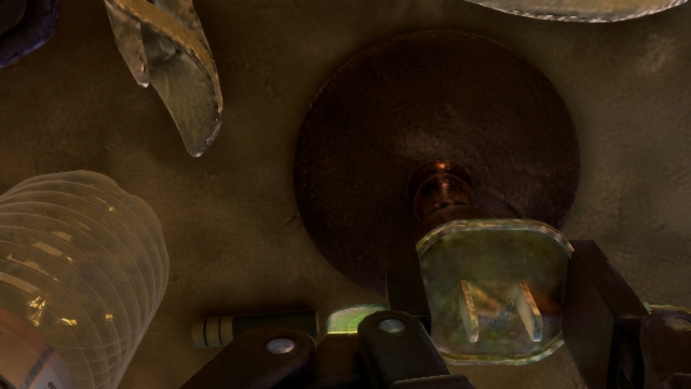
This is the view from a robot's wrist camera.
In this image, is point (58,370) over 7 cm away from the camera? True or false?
true
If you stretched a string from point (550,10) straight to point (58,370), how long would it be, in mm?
163 mm
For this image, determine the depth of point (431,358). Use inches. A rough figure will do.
5 in
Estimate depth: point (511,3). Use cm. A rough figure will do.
22 cm
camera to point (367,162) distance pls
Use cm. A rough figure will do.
24 cm
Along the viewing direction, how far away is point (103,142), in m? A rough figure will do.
0.25 m
